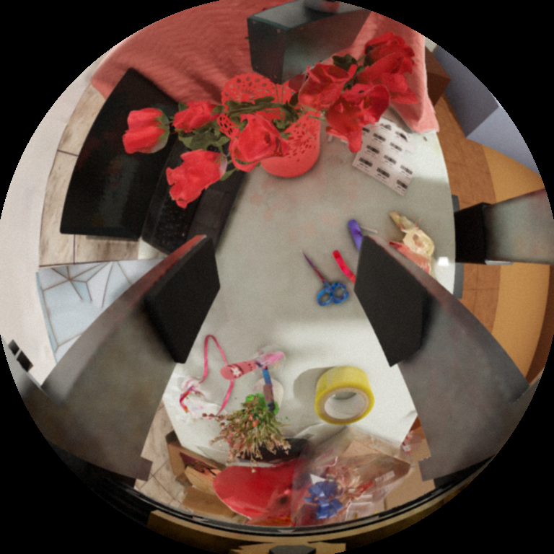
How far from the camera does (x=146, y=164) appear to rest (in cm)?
34.2

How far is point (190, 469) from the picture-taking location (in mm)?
470

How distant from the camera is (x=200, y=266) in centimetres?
6.0

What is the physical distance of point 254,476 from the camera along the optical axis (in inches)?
14.14

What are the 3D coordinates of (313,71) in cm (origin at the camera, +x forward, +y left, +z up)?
(7.2, -2.3, 13.0)

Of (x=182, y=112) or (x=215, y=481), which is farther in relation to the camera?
(x=215, y=481)

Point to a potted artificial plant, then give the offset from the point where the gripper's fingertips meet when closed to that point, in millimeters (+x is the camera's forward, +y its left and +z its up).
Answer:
(240, 429), offset (184, 66, -268)

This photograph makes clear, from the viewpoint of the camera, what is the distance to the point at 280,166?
28.7cm

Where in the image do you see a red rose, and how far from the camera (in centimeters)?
[254, 143], 11.0 centimeters

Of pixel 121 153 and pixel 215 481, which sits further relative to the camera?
pixel 215 481

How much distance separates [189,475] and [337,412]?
2.620 feet

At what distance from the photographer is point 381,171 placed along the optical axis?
300mm

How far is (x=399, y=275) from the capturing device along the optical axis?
0.043 metres

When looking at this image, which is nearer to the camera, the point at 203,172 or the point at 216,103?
the point at 203,172

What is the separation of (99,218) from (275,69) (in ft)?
1.453

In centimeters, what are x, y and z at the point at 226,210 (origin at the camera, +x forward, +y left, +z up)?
(36.4, 10.0, 13.1)

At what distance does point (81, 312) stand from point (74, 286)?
0.156ft

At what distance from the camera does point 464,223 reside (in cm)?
30.7

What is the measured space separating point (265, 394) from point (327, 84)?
0.381m
